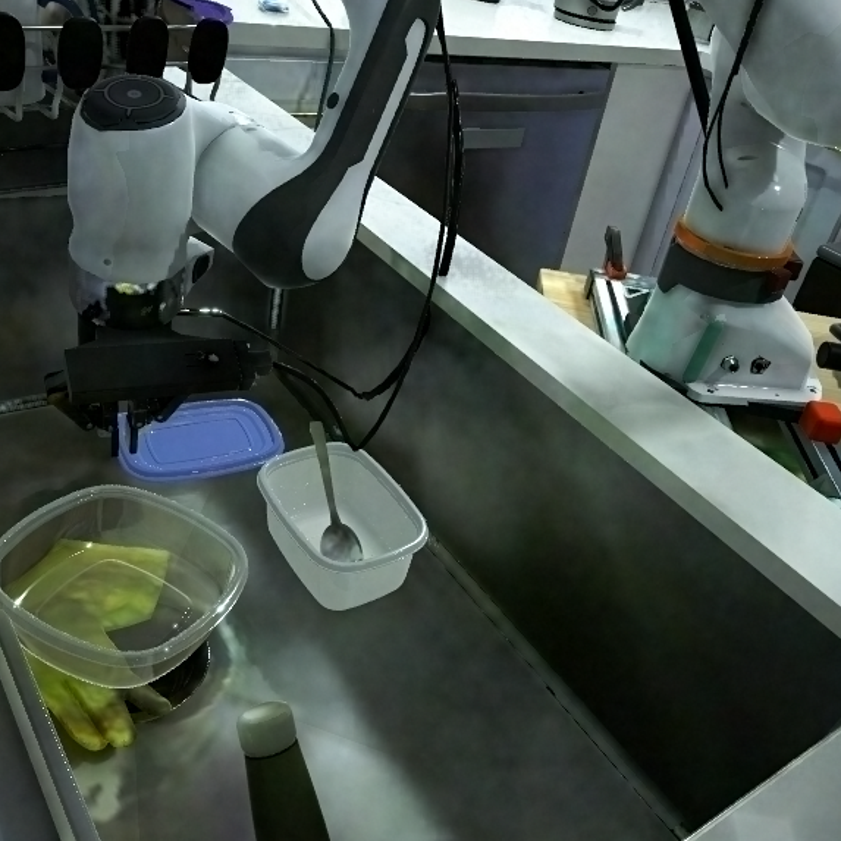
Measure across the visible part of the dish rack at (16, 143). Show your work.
Actual size ≈ 12.8 cm
Edges: (43, 25), (52, 187)
Size in the image = √((52 - 43)² + (187 - 25)²) = 162 px
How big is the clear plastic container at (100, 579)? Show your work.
Actual size ≈ 16.7 cm
Edges: (33, 512), (196, 650)
Size in the image = √((196 - 33)² + (650 - 512)²) = 214 px
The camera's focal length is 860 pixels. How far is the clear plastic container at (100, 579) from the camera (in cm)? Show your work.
Distance from the camera = focal length × actual size / size in the image = 860 × 16.7 / 214 = 67.1 cm
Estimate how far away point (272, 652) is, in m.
0.677
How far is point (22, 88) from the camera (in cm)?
68.3
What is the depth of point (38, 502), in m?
0.762
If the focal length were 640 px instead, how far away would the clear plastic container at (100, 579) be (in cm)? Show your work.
Distance from the camera = focal length × actual size / size in the image = 640 × 16.7 / 214 = 49.9 cm
